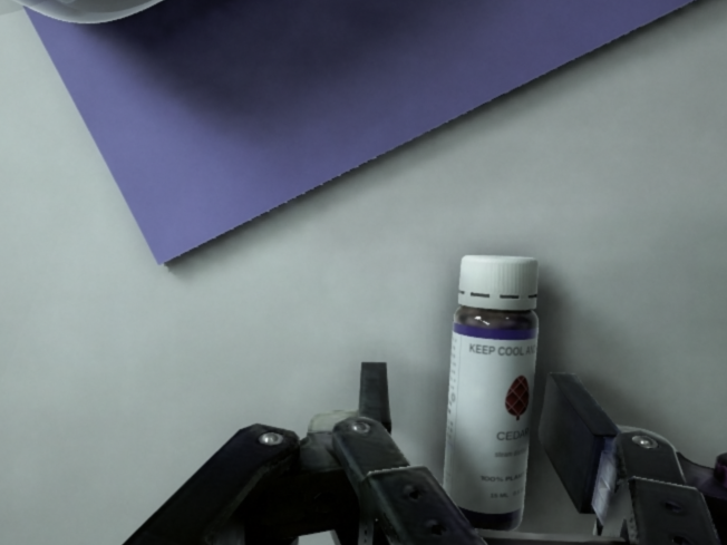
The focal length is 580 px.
Question: What distance is the spot at (354, 41) from the robot's fingertips? Report lengths in meters.
Answer: 0.107 m.

Question: by how far is the spot at (354, 6) above or below the gripper axis in the wrist cam image
Report lengths in meters.
Answer: 0.108 m up.

Question: Is the spot at (354, 6) located at the right of the gripper, in this picture?
Answer: No.

Question: How far is the spot at (185, 20) from my fingertips? Report lengths in meters.
Answer: 0.134 m.

